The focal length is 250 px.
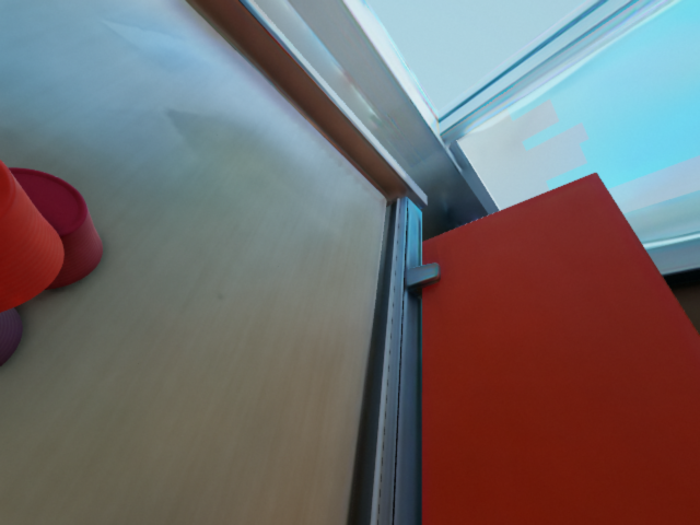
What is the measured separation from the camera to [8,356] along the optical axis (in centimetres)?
18.8

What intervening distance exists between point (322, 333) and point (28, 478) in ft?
0.95

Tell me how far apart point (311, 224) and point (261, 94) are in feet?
0.86

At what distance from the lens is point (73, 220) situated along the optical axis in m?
0.18

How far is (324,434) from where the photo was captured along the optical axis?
1.145ft

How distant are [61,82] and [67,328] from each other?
0.847 ft

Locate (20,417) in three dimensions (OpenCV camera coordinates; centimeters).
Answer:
(-24.2, 11.4, 18.7)

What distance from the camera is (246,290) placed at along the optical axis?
0.34m

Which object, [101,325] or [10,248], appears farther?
[101,325]

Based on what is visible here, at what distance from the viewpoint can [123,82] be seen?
0.31 metres

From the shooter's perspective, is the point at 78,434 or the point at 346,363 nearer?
the point at 78,434

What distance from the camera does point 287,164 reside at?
46.3cm

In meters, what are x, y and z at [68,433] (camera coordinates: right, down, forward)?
(-0.221, 0.134, 0.200)

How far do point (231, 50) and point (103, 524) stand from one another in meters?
0.64

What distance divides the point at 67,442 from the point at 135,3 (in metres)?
0.53

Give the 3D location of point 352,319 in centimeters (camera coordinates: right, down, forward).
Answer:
(0.5, 10.3, 45.6)

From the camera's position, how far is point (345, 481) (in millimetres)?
349

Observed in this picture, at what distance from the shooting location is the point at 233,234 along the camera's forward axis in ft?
1.14

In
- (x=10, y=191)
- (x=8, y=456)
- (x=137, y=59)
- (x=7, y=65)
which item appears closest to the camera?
(x=10, y=191)

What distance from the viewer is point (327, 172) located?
1.775 ft

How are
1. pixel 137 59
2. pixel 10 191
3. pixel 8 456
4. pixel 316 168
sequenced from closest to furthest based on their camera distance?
1. pixel 10 191
2. pixel 8 456
3. pixel 137 59
4. pixel 316 168

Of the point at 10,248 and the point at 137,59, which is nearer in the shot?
the point at 10,248

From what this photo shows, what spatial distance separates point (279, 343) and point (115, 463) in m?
0.18
